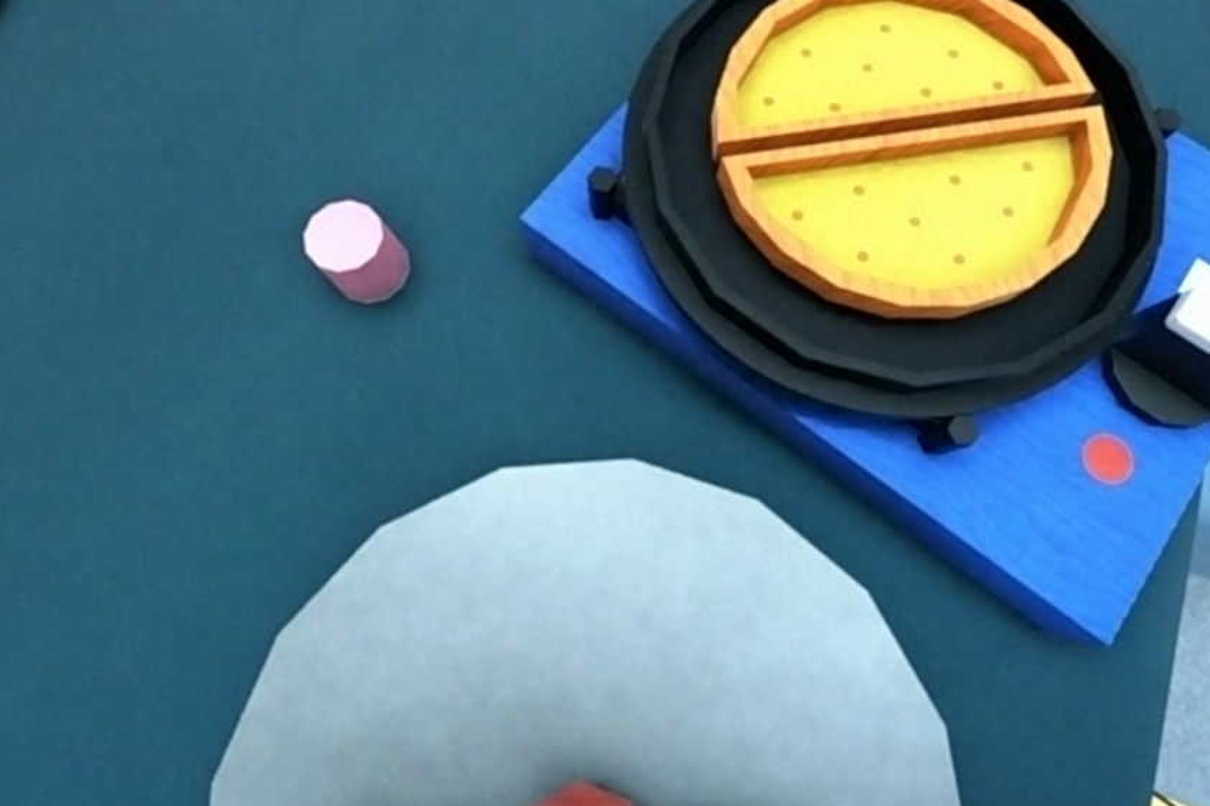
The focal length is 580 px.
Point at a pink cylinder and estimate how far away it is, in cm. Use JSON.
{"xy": [342, 227], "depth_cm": 18.2}
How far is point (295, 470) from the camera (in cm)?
18.7
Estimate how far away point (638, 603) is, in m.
0.13
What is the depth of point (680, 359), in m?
0.19
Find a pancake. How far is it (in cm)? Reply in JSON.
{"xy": [861, 190], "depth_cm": 16.4}
